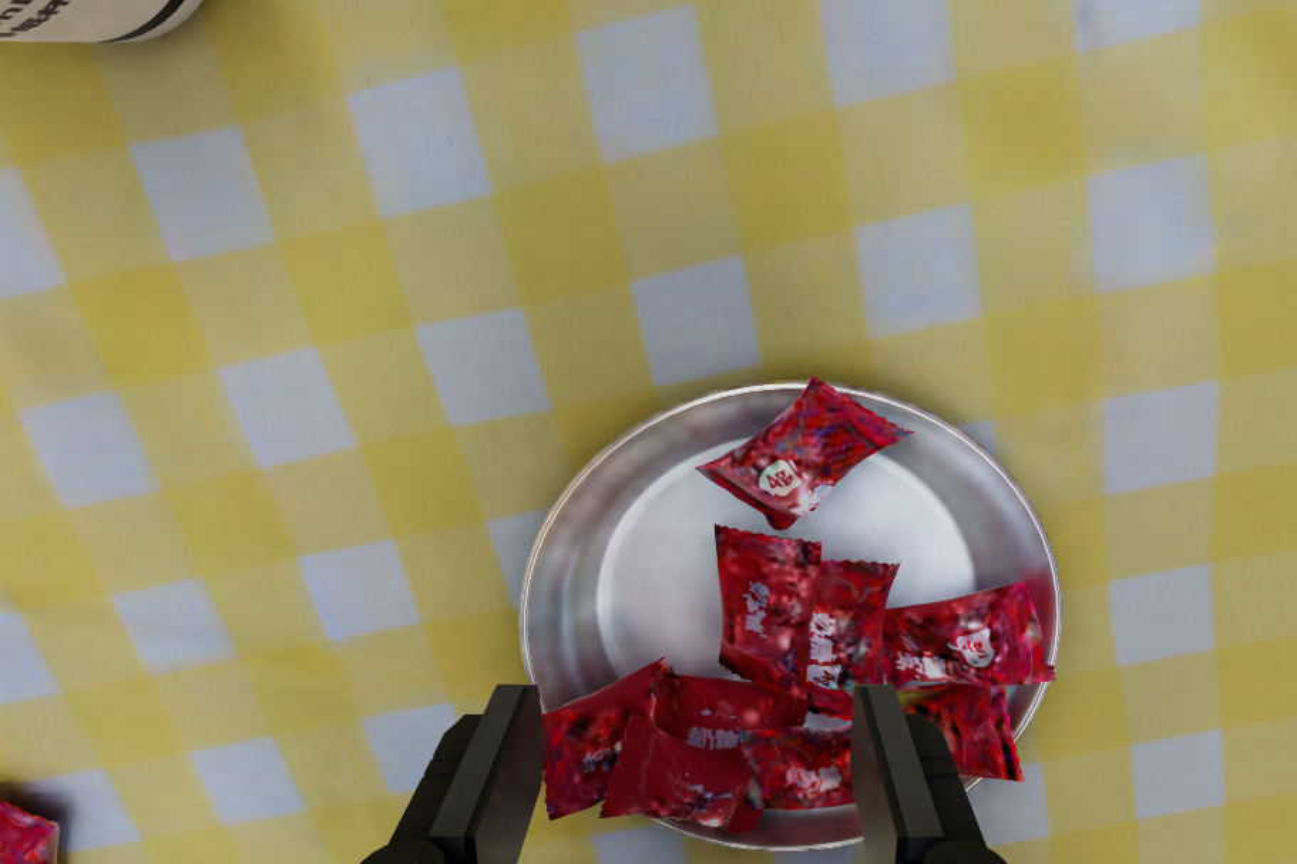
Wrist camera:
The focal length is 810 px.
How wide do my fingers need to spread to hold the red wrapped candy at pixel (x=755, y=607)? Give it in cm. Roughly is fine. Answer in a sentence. To grasp the red wrapped candy at pixel (x=755, y=607), the gripper must open about 2 cm.
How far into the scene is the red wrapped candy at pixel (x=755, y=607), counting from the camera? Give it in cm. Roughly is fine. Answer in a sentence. The depth of the red wrapped candy at pixel (x=755, y=607) is 21 cm.
